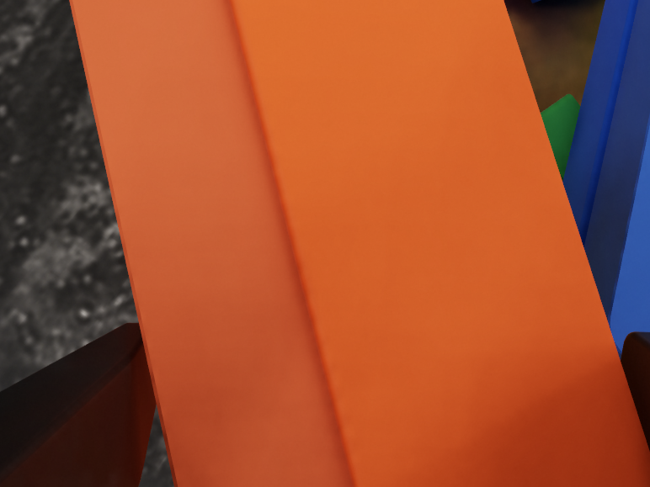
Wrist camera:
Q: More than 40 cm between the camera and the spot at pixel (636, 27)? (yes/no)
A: No.
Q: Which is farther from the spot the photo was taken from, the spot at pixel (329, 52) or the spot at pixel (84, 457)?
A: The spot at pixel (329, 52).
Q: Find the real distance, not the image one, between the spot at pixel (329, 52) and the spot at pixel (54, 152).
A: Around 16.0 cm.
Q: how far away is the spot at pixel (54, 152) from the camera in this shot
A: Around 23.8 cm.
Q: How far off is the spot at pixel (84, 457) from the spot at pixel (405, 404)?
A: Around 3.7 cm.
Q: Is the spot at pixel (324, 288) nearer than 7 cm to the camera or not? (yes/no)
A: No.
